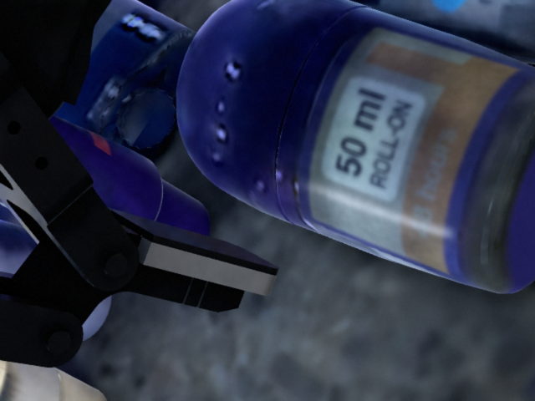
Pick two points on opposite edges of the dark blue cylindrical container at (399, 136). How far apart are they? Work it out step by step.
Actual size ~ 5.3 cm
Edge pixels: (397, 262), (471, 41)
Apparent size = sqrt((471 - 397)**2 + (262 - 41)**2) = 233 px
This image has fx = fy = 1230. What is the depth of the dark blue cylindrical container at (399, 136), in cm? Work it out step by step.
Distance from the camera = focal length * actual size / apparent size = 1230 * 5.3 / 233 = 28.0 cm
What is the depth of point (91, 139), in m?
0.31
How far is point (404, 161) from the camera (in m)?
0.27
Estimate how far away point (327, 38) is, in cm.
29.5
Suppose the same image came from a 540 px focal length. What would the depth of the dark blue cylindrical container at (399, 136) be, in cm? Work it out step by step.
Distance from the camera = focal length * actual size / apparent size = 540 * 5.3 / 233 = 12.3 cm
